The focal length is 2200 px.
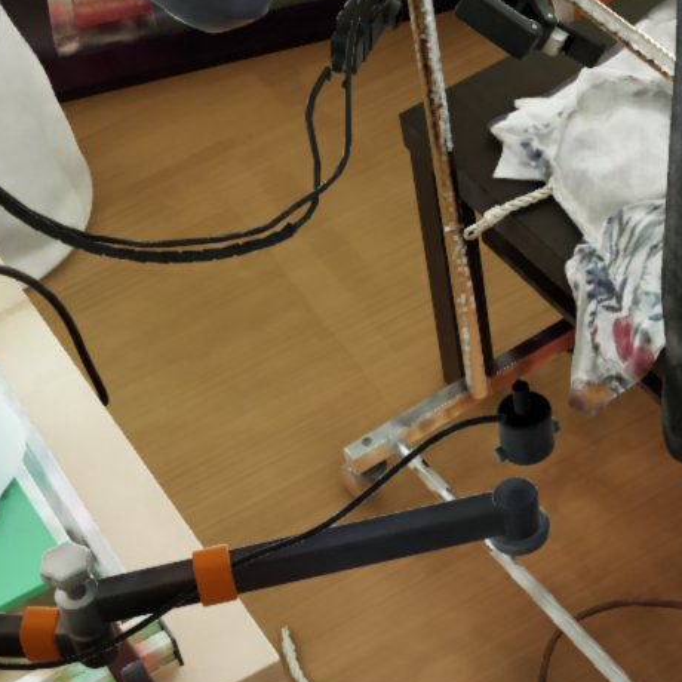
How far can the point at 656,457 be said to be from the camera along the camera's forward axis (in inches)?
106.42

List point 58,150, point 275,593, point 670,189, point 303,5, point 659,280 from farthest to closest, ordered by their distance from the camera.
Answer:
point 303,5 > point 58,150 > point 275,593 > point 659,280 > point 670,189

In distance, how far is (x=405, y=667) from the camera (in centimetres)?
254.4

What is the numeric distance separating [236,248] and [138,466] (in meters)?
0.361

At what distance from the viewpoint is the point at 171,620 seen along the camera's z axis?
1.722 m

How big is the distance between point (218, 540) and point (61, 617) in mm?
1582

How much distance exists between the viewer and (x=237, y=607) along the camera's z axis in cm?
172.1

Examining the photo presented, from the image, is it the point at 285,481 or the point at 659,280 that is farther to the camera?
the point at 285,481

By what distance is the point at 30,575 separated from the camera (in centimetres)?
171.6

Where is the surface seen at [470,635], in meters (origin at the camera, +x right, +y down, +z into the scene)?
(0.151, 0.342, 2.561)

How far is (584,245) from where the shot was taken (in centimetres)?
230.4

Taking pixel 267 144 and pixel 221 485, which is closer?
pixel 221 485

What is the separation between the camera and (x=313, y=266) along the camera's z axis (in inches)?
119.54

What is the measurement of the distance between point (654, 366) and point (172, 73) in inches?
52.51

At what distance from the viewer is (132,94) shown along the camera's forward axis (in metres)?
3.366

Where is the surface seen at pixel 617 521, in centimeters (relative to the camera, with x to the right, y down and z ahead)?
(33.1, 21.6, 264.4)

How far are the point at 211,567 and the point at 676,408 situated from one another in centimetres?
54.4
